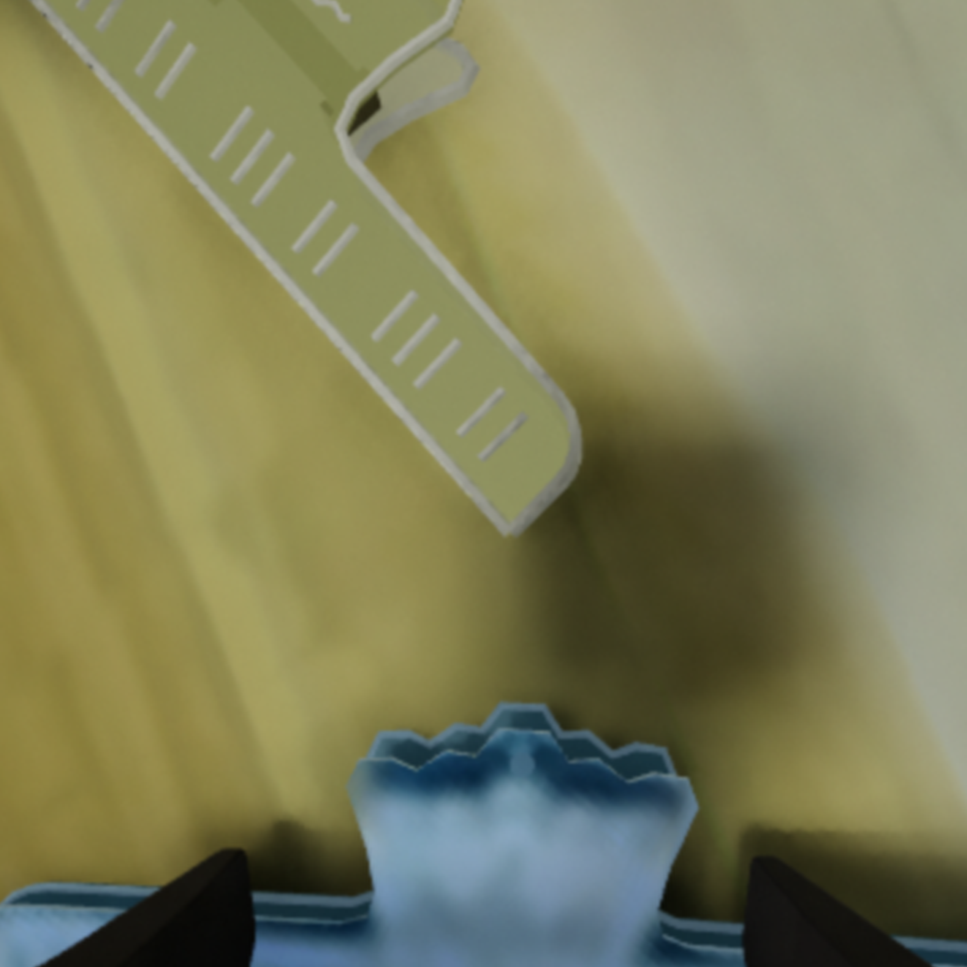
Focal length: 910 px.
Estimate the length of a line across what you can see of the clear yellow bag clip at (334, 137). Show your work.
Physical span ≈ 4.1 cm
Edge pixels: (233, 227), (447, 38)
Apparent span = √((447 - 233)² + (227 - 38)²) = 286 px
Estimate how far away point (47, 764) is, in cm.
12.8
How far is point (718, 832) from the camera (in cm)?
12.3
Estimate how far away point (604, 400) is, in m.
0.13
